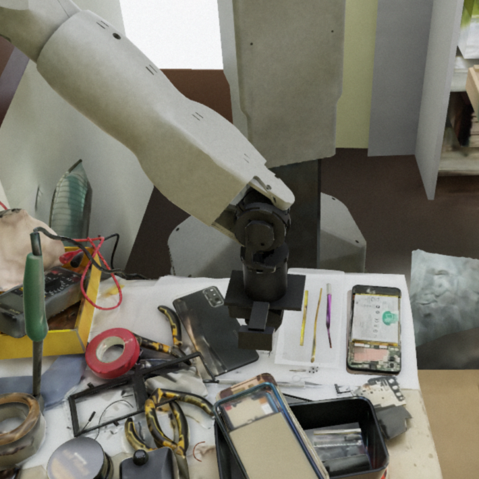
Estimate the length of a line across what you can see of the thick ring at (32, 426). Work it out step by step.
Real size ≈ 9.1 cm
Edge pixels: (2, 394), (9, 464)
Apparent size = sqrt((9 - 2)^2 + (464 - 394)^2) = 70 px
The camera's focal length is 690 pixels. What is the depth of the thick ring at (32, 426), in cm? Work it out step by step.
Distance = focal length * real size / apparent size = 690 * 9.1 / 70 = 89.7 cm
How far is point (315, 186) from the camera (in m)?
1.35
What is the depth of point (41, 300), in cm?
84.2
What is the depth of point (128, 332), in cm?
98.7
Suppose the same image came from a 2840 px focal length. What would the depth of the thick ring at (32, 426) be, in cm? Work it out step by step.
Distance = focal length * real size / apparent size = 2840 * 9.1 / 70 = 369.2 cm
